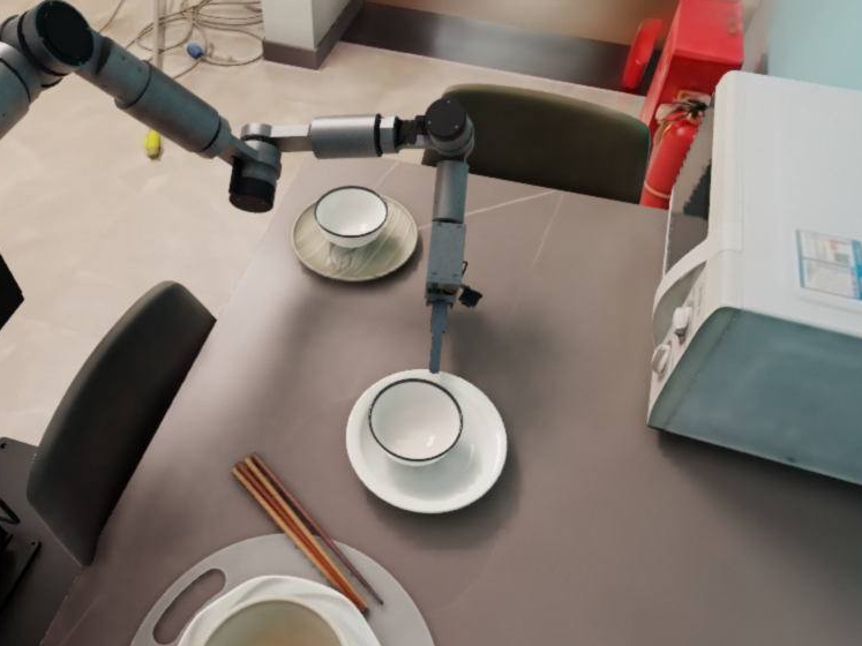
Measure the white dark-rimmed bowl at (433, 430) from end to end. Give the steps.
Physical size ≈ 11.6 cm
Edges: (383, 388), (447, 453)
Apparent size = √((447 − 383)² + (453 − 388)²) = 91 px
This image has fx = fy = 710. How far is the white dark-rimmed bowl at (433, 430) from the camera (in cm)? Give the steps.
Distance = focal length × physical size ÷ apparent size = 710 × 11.6 ÷ 91 = 90.5 cm
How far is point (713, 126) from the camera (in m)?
0.957
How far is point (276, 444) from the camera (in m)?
0.923
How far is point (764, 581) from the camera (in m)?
0.806
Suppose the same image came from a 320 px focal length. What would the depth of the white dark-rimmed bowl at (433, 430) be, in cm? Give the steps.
Distance = focal length × physical size ÷ apparent size = 320 × 11.6 ÷ 91 = 40.8 cm
